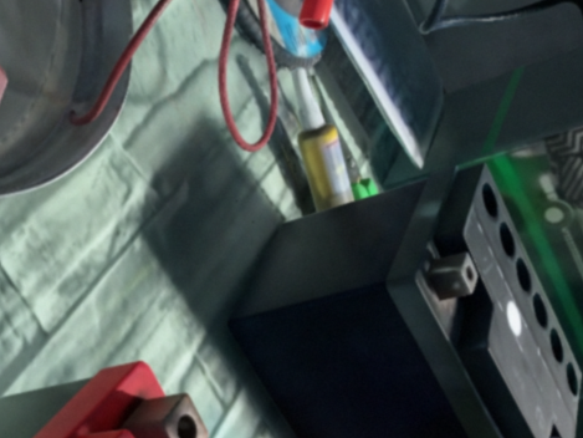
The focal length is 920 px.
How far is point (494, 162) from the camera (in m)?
0.448
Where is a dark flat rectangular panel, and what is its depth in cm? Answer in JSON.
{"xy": [393, 72], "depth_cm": 45.9}
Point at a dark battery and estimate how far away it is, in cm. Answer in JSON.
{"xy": [458, 410], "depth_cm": 33.2}
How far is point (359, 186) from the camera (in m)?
0.440
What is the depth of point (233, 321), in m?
0.347
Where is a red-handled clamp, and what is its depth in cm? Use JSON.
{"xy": [317, 11], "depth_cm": 30.0}
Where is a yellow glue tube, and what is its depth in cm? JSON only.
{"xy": [321, 163], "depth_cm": 39.7}
